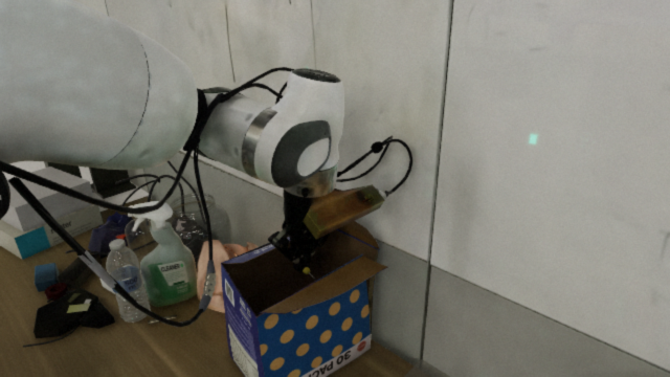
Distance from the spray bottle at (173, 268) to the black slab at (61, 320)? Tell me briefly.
About 26.4 centimeters.
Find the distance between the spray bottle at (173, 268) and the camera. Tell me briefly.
98.9 centimeters from the camera.
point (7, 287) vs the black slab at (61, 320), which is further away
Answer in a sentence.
That would be point (7, 287).
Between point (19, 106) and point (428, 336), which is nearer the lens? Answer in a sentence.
That would be point (19, 106).
